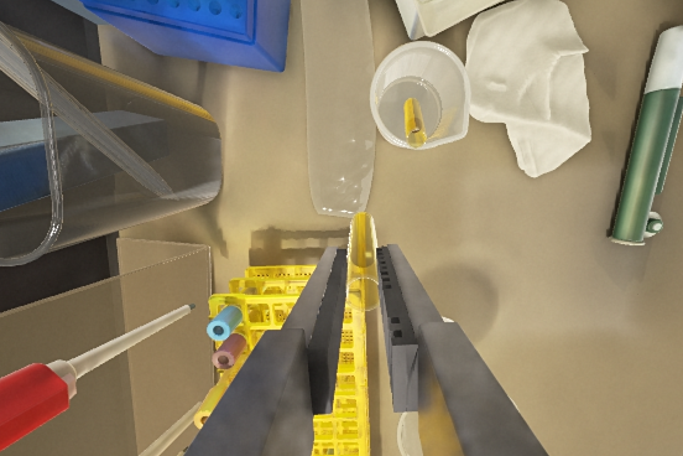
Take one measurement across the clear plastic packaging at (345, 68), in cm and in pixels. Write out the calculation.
Physical span ~ 5.6 cm
Edge pixels: (305, 71), (374, 66)
Span in the image = sqrt((374 - 305)**2 + (71 - 66)**2) = 69 px
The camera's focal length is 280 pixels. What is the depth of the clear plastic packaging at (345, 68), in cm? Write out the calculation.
Distance from the camera = focal length * physical span / span in the image = 280 * 5.6 / 69 = 22.7 cm
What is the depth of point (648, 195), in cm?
22.6
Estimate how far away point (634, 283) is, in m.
0.265
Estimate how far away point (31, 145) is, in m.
0.146
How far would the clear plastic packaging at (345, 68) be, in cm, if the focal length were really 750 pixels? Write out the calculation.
Distance from the camera = focal length * physical span / span in the image = 750 * 5.6 / 69 = 60.9 cm
